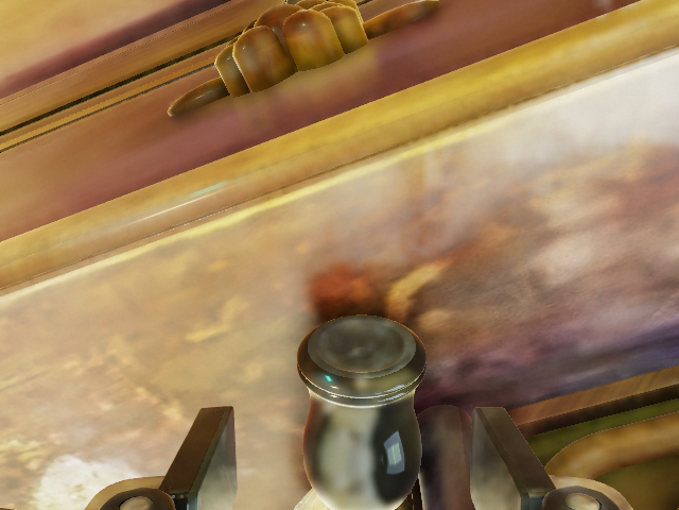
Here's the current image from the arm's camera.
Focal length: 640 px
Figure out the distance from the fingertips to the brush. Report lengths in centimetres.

~3.3 centimetres

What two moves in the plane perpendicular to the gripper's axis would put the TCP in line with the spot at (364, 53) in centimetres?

Right 0.7 centimetres; up 10.4 centimetres

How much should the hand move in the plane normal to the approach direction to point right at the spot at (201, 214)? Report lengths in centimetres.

Left 4.2 centimetres; up 4.8 centimetres

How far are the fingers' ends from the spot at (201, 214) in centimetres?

~7.6 centimetres

